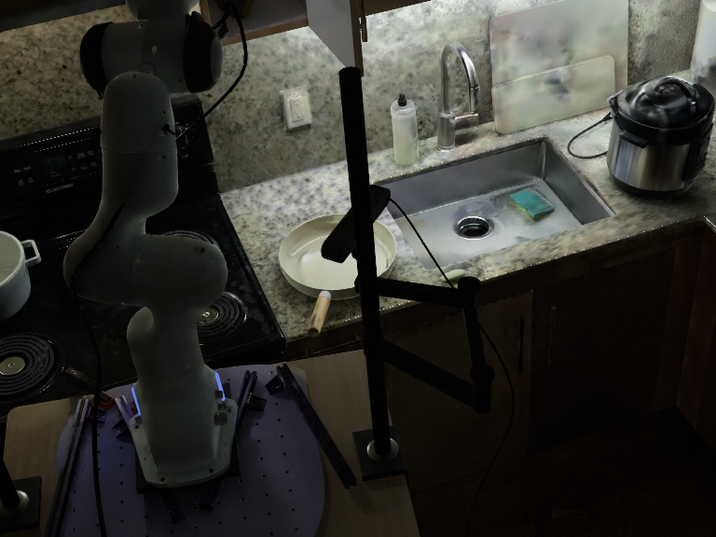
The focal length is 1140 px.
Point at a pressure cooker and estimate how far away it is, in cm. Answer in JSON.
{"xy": [643, 158], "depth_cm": 281.8}
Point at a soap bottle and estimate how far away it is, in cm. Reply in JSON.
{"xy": [402, 130], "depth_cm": 299.6}
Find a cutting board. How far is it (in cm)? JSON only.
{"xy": [515, 96], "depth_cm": 311.2}
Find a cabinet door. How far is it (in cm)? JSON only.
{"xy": [587, 318], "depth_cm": 296.4}
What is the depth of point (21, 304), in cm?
262.1
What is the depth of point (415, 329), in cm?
276.8
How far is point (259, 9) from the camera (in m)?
2.540
